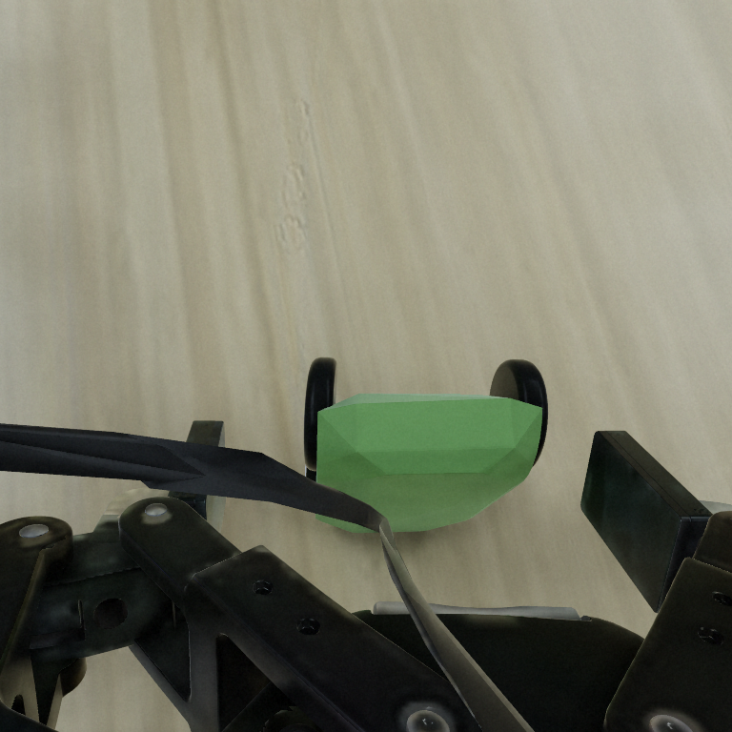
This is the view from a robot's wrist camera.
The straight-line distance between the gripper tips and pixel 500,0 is 264 millimeters.
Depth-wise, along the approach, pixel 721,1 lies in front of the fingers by 215 millimeters.
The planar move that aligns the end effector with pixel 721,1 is 185 millimeters to the right and 134 millimeters up.
